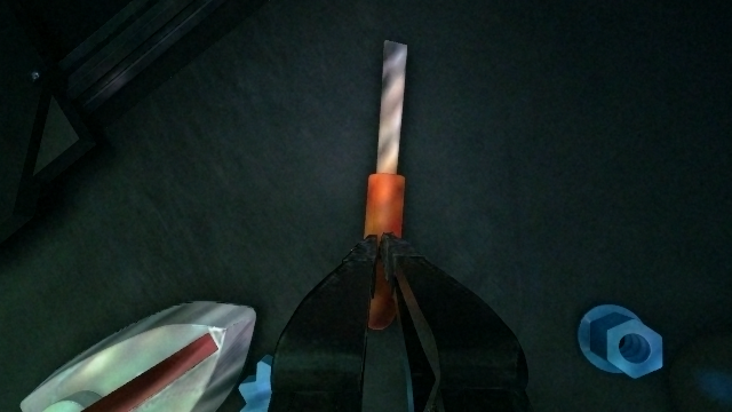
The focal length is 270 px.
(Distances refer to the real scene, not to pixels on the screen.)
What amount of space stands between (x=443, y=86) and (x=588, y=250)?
0.120 meters

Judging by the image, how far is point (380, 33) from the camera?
0.169 m

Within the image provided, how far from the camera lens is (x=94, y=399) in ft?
0.434

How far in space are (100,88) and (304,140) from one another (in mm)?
143

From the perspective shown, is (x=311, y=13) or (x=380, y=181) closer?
(x=380, y=181)

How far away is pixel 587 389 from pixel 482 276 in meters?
0.074

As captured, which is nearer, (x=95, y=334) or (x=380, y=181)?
(x=380, y=181)

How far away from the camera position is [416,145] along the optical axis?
0.159 meters

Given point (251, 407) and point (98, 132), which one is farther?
point (98, 132)

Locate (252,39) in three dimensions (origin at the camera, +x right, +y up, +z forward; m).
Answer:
(-0.074, 0.109, 0.177)

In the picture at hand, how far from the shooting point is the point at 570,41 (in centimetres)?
15.7

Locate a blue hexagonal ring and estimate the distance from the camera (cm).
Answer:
[603, 325], 13.1 cm

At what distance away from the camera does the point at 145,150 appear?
177 millimetres

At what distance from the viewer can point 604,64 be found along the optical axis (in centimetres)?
15.4

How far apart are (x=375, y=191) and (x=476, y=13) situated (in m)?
0.128

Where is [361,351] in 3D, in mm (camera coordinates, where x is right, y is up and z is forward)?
(-1, -32, 60)

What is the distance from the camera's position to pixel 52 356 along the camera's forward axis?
0.553 ft

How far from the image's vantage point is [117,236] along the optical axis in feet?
0.566
